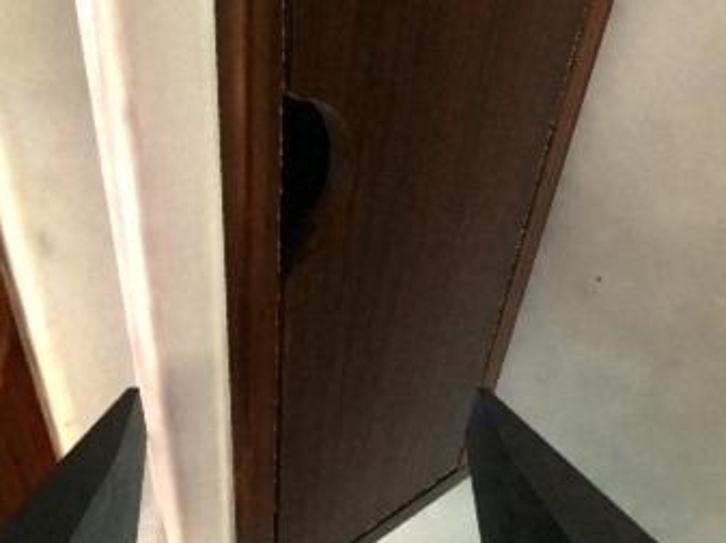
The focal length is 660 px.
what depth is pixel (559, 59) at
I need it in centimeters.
20.0 cm
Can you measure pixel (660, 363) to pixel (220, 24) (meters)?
0.180 m
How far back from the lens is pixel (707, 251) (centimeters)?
20.7 cm
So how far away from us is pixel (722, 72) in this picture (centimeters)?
19.1 cm
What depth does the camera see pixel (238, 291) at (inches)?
5.9 in
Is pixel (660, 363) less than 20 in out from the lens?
Yes
